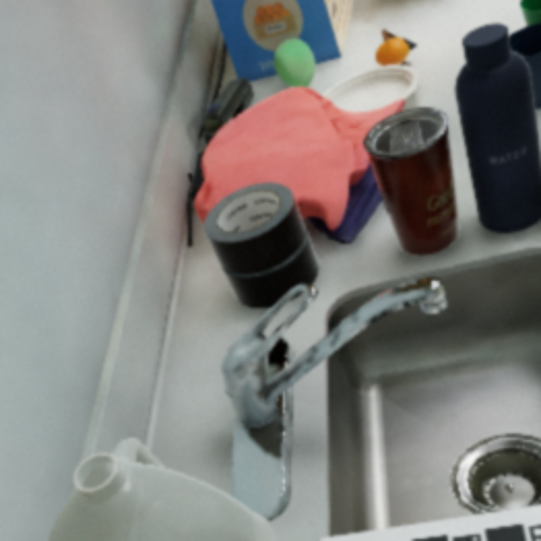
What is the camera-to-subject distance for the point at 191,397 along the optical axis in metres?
0.98

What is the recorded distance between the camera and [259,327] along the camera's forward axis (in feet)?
2.81

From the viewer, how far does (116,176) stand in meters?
1.09

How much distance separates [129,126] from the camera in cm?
118.4

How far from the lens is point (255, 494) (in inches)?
32.37

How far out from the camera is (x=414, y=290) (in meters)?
0.78

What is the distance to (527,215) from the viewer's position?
3.335ft

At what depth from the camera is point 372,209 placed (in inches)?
44.82
